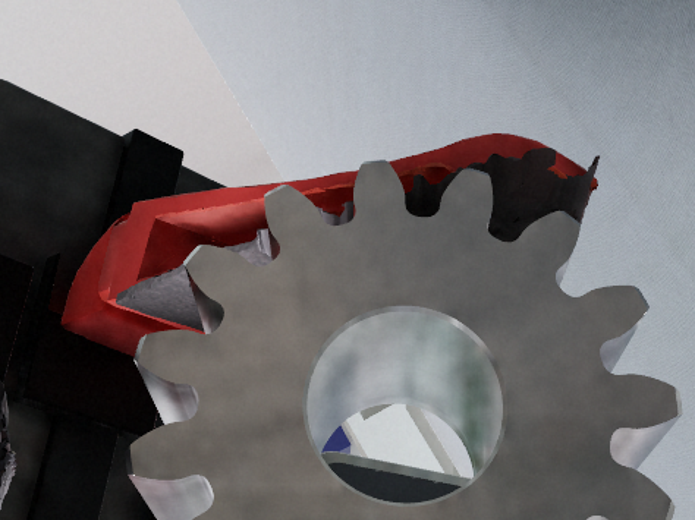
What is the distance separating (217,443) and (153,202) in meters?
0.06

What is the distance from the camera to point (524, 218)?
11.2cm

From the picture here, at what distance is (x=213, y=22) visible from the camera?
82.3 centimetres

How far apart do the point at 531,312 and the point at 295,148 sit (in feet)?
2.21

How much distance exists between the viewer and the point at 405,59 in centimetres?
47.5

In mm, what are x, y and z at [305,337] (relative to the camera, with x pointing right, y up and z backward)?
(-3, -6, -95)

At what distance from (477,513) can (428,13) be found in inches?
13.93

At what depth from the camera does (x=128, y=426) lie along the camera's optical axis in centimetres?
16.1

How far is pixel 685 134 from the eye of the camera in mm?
299

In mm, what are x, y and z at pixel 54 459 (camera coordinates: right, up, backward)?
(-37, -25, -154)

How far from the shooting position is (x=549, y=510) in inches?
3.51

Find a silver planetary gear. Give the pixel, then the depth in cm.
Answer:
(560, 441), 9.1 cm

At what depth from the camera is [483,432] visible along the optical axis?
106 millimetres

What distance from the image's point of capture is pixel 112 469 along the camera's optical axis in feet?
0.53

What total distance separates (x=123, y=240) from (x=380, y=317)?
6.2cm
